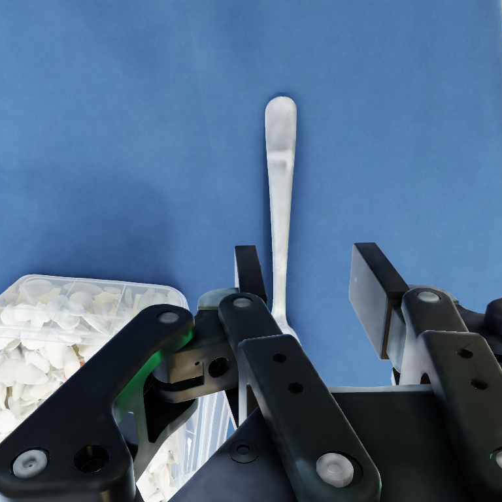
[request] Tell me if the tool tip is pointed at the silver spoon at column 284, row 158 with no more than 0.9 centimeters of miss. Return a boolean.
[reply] false
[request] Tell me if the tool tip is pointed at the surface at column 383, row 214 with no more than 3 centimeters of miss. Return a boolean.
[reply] false
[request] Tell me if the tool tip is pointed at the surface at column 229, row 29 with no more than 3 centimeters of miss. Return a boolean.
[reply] false
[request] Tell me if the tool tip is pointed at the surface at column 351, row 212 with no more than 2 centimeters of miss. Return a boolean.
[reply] false
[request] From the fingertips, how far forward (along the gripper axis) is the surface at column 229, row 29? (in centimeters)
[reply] approx. 7.3 centimeters
